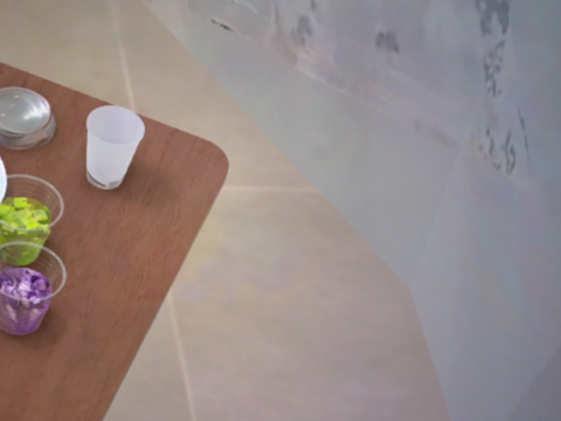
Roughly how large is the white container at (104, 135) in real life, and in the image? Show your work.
True size: about 11.0 cm
Edge pixels: (115, 105), (115, 188)
Size in the image = 188 - 105 = 83 px
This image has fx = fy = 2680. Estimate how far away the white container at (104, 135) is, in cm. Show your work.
Depth = focal length * true size / size in the image = 2680 * 11.0 / 83 = 355.2 cm
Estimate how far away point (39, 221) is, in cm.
336.6
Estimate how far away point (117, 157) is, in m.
3.45
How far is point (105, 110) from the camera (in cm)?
348.1
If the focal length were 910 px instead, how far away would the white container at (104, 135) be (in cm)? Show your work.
Depth = focal length * true size / size in the image = 910 * 11.0 / 83 = 120.6 cm
